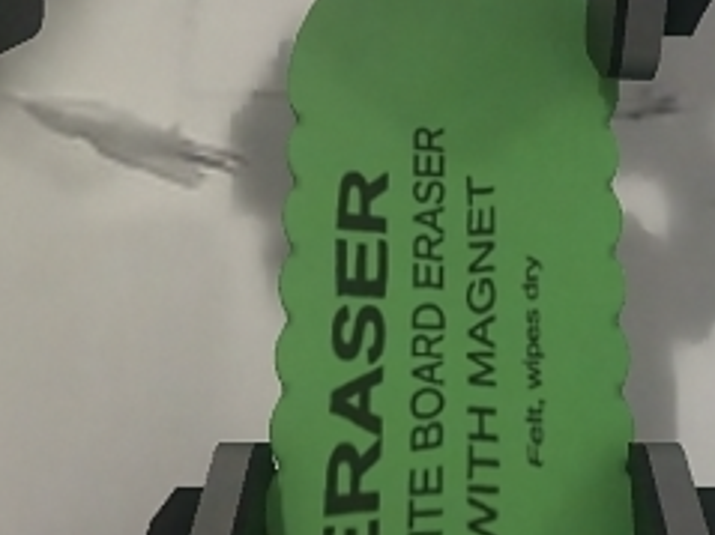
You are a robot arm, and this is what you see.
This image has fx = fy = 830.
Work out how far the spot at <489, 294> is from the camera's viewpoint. 0.125 metres
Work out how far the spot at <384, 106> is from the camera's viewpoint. 0.129 metres
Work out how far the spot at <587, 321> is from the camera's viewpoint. 0.122 metres
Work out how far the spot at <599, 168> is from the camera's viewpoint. 0.124 metres
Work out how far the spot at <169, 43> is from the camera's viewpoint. 0.230 metres
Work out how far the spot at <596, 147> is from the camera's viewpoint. 0.125 metres
